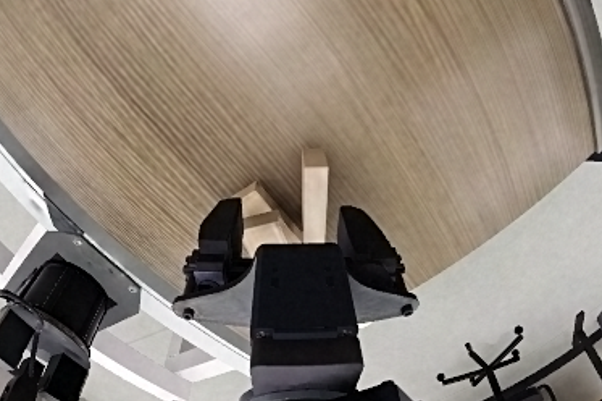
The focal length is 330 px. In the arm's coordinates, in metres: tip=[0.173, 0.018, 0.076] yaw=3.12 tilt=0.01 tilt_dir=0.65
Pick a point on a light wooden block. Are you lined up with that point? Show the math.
Light wooden block: at (317, 222)
Going straight down, the gripper lands at: (290, 172)
Gap right in the image ~ 0.016 m
Gap up in the image ~ -0.022 m
Image right, in the arm's axes = (cos(yaw), sin(yaw)) = (cos(3.12), sin(3.12)) = (-1.000, 0.022)
Image up, in the arm's axes = (-sin(yaw), cos(yaw)) = (-0.022, -1.000)
Move = gap right * image right + gap up * image up = 0.016 * (-1.000, 0.022) + (-0.022) * (-0.022, -1.000) = (-0.016, 0.022) m
Target = tip + move = (0.173, 0.018) + (-0.016, 0.022) = (0.157, 0.040) m
Length of the move = sqrt((-0.016)**2 + 0.022**2) = 0.027 m
Lined up (within 0.02 m)? 0.027 >= 0.02, so no
